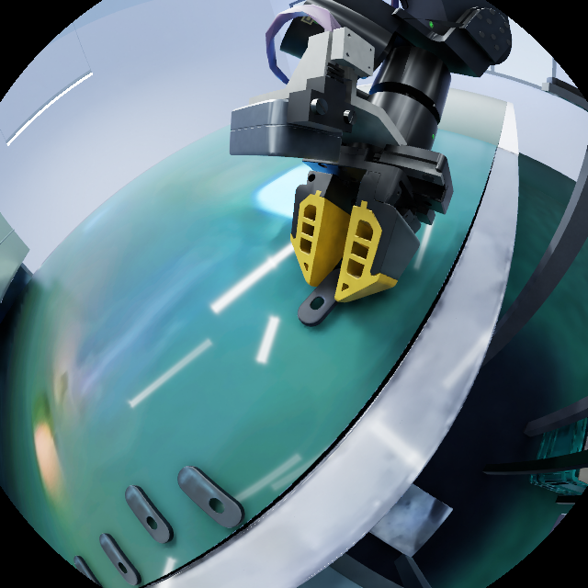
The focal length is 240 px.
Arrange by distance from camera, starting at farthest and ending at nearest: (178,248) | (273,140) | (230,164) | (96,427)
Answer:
(230,164) → (178,248) → (96,427) → (273,140)

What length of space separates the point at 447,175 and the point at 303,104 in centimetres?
8.6

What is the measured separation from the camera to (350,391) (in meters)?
0.129

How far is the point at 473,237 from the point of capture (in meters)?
0.179

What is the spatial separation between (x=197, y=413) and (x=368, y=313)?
0.134 m

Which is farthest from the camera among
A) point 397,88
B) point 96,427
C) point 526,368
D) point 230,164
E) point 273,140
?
point 526,368

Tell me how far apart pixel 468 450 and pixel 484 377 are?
0.285 metres

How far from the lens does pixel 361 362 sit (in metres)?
0.138

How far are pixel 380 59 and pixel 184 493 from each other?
0.307 metres

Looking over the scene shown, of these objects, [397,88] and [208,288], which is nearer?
[397,88]

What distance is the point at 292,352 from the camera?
6.03 inches

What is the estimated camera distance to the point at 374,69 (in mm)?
106

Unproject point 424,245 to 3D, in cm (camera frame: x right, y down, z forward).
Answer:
(11.2, -4.1, 18.3)

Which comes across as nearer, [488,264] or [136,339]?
[488,264]

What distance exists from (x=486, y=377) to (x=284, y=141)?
39.92 inches

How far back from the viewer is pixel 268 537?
0.084 m

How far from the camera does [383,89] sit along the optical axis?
0.117m

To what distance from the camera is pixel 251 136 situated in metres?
0.083

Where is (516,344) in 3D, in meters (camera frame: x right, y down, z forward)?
(0.938, 0.211, 0.695)

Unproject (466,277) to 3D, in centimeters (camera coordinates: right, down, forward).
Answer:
(13.6, -1.3, 15.7)

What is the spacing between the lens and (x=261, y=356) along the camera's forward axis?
156 millimetres

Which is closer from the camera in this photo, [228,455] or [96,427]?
[228,455]

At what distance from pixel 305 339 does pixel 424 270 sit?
10.5 centimetres
